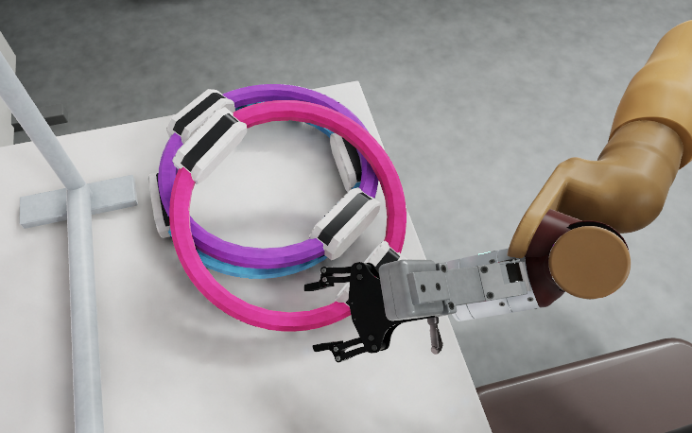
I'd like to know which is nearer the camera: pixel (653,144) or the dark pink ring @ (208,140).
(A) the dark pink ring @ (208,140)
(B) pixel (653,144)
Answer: (B) pixel (653,144)
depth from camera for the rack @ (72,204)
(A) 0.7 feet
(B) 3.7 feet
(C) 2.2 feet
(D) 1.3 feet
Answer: (C) 2.2 feet
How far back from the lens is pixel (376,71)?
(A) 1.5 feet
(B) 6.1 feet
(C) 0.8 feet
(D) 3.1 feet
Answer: (B) 6.1 feet
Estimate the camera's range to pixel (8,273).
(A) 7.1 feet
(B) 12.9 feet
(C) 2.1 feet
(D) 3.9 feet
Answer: (C) 2.1 feet
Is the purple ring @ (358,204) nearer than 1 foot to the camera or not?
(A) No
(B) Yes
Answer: (A) No
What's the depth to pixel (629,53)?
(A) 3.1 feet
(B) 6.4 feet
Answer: (B) 6.4 feet
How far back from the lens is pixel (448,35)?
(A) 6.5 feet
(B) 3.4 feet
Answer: (A) 6.5 feet
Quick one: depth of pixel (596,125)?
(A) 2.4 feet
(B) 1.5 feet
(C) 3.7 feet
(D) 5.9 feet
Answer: (D) 5.9 feet
